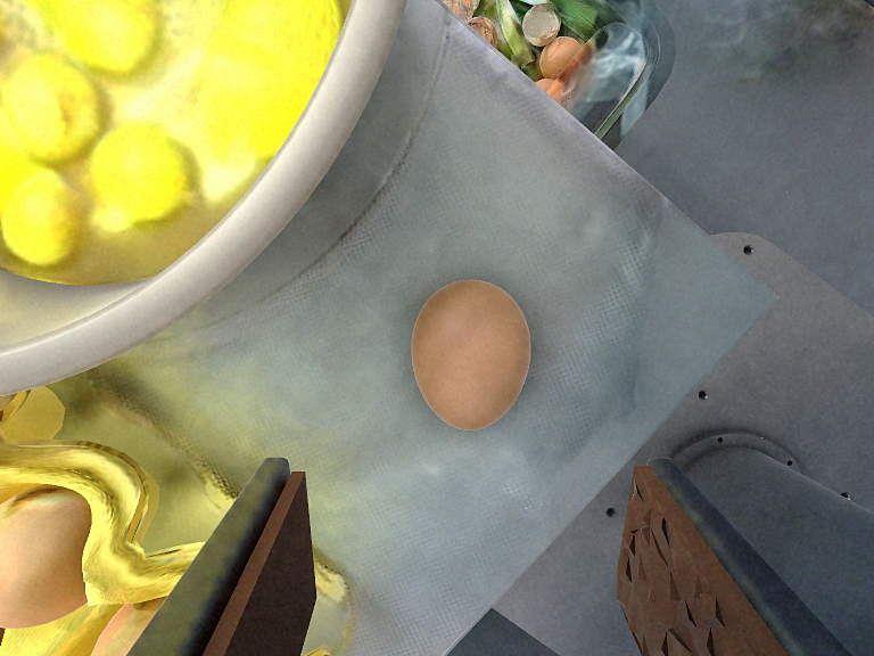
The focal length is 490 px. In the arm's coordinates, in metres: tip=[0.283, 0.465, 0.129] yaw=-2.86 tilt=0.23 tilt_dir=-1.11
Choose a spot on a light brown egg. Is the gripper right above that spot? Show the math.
Light brown egg: pixel (475, 328)
Where the gripper would land: (462, 409)
Offset right in the image ≈ 0.003 m
Offset up in the image ≈ 0.026 m
Image right, in the arm's axes = (cos(yaw), sin(yaw)) = (cos(-2.86), sin(-2.86)) = (-0.961, -0.278)
Image up, in the arm's axes = (-sin(yaw), cos(yaw)) = (0.278, -0.961)
Move = offset right × image right + offset up × image up = 0.003 × (-0.961, -0.278) + 0.026 × (0.278, -0.961) = (0.004, -0.026) m
Target = tip + move = (0.283, 0.465) + (0.004, -0.026) = (0.287, 0.439) m
Length of the move = √(0.004² + (-0.026)²) = 0.026 m
Lined up (within 0.02 m)? 0.026 ≥ 0.02, so no
